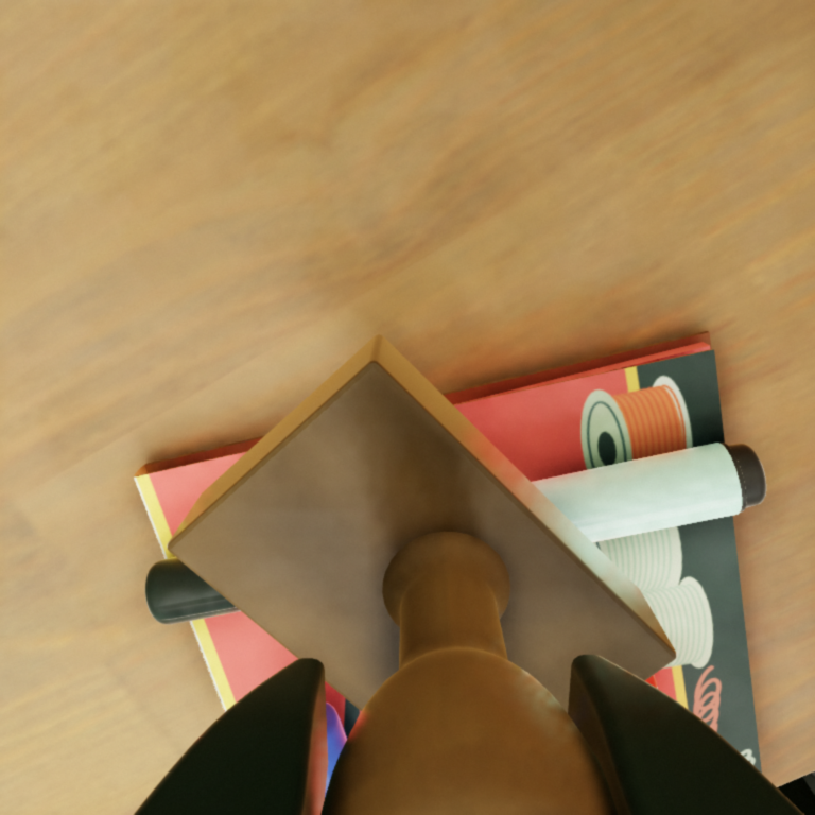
How far across, left or right, is the marker at <628, 484> from the jaws?
(1) 3.9 cm to the right (2) 3.9 cm to the left

1

Ignoring left-right and up-down, how far ahead of the fingers along the tool axis is the marker at <628, 484>?
(1) 7.1 cm (2) 15.5 cm

1

